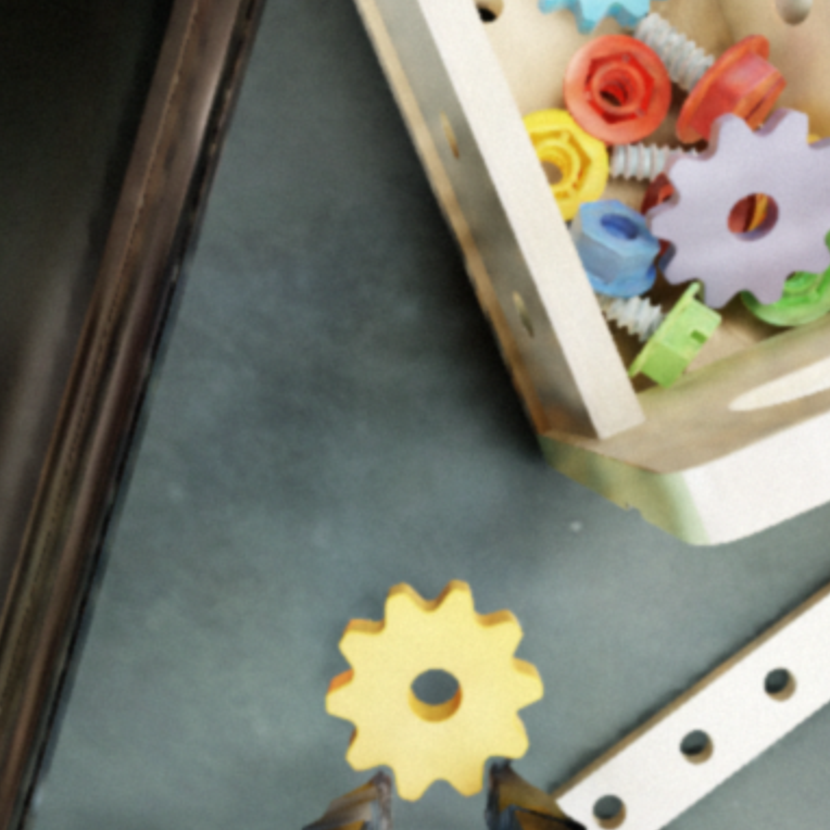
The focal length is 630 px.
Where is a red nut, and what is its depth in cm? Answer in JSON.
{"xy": [642, 74], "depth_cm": 19.7}
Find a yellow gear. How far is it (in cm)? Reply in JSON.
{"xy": [444, 733], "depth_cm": 15.9}
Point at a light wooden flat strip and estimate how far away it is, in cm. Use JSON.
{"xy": [737, 698], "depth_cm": 21.7}
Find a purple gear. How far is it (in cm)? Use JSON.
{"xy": [791, 159], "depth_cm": 16.7}
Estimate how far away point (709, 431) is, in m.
0.110
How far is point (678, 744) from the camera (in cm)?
21.7
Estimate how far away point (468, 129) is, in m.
0.150
